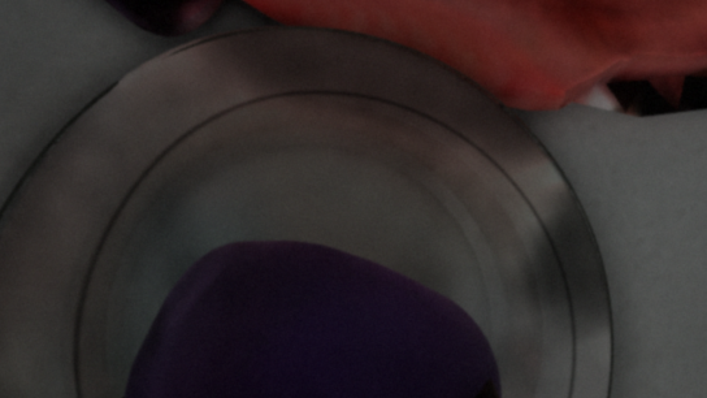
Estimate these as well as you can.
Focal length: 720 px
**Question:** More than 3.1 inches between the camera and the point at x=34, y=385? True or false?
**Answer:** true

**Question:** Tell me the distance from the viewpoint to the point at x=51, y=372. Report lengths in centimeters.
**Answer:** 16.3 centimeters

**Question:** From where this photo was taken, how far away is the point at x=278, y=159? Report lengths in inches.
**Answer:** 7.9 inches

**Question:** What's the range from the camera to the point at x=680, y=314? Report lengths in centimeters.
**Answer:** 22.3 centimeters

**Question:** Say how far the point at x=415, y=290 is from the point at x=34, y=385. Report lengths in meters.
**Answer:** 0.091 meters

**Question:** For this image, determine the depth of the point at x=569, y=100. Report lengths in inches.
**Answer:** 8.9 inches

